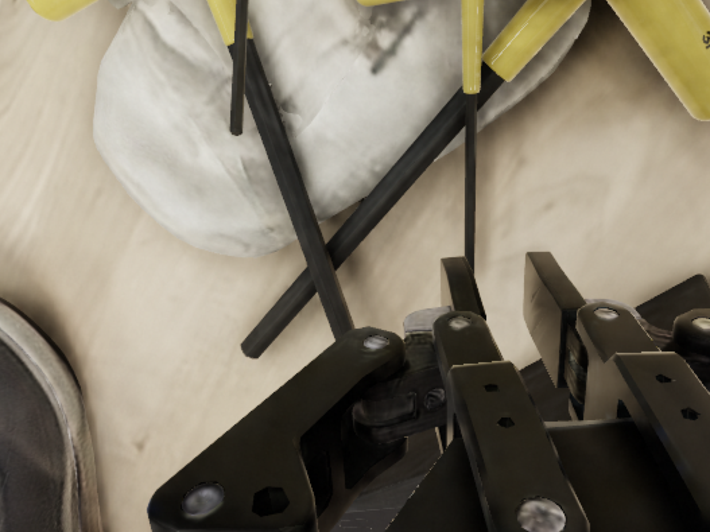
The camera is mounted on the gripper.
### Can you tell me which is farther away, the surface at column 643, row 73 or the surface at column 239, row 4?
The surface at column 643, row 73.

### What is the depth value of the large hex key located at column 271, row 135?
21 cm.

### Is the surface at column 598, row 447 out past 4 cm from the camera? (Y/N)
Y.

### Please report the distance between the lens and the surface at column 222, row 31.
20 cm.

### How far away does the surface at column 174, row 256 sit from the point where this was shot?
26 cm.

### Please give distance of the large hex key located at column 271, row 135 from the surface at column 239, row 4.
6 cm.

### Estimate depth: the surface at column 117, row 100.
22 cm.

